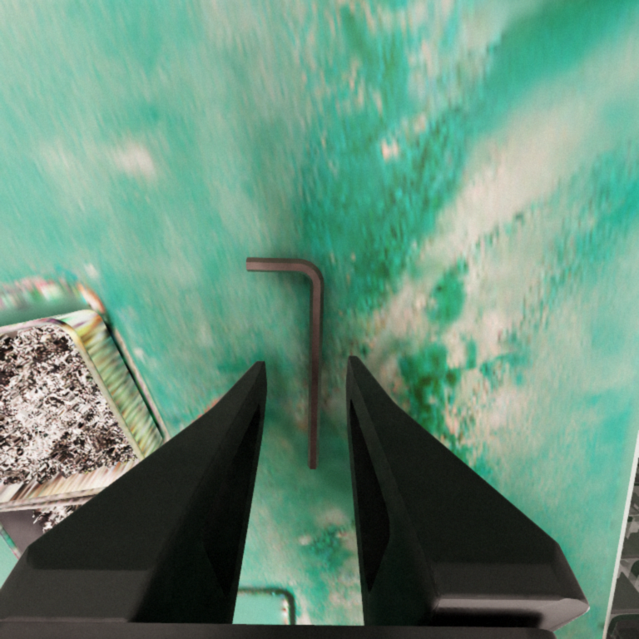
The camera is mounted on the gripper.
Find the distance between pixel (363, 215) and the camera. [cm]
The camera sees pixel (363, 215) at a depth of 11.8 cm.
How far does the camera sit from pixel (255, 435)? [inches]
Pixel (255, 435) appears at a camera distance of 4.1 in.
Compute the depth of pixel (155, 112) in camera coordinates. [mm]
In camera coordinates, pixel (155, 112) has a depth of 107 mm.
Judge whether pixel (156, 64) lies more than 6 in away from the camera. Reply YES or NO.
NO
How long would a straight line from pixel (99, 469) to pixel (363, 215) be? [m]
The straight-line distance between pixel (99, 469) and pixel (363, 215) is 0.160 m.
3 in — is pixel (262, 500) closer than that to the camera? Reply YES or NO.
NO
